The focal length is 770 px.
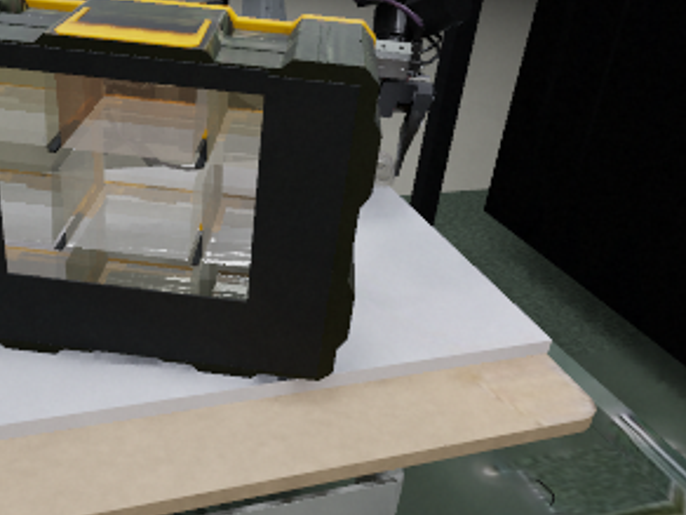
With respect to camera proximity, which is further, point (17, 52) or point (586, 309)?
point (586, 309)

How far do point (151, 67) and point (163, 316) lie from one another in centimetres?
23.2

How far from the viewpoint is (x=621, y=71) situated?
1.860 m

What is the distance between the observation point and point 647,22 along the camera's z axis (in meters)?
1.792

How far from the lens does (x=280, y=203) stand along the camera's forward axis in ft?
2.102

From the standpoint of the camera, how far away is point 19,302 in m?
0.691

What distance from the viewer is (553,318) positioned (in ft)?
6.968

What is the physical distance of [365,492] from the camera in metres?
0.952

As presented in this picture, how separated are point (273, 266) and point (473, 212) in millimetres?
2017

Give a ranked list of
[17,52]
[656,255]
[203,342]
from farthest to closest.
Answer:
[656,255], [203,342], [17,52]

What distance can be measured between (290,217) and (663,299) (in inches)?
56.55

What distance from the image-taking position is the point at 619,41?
73.15 inches

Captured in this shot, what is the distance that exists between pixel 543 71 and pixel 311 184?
1.636m

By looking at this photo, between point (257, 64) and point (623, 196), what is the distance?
1514 mm

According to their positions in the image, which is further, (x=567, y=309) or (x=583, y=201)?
(x=567, y=309)

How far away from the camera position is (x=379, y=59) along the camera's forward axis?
34.40 inches

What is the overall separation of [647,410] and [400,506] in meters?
0.695

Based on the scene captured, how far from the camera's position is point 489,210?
2.362 m

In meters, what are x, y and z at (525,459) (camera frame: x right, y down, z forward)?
(0.370, 0.415, 1.640)

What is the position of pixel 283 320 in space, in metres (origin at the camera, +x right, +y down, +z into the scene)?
(-0.055, 0.058, 0.700)

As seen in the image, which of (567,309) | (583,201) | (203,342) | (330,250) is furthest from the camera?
(567,309)

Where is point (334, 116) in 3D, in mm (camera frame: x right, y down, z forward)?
(-7, -109, 603)

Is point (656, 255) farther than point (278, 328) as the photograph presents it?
Yes
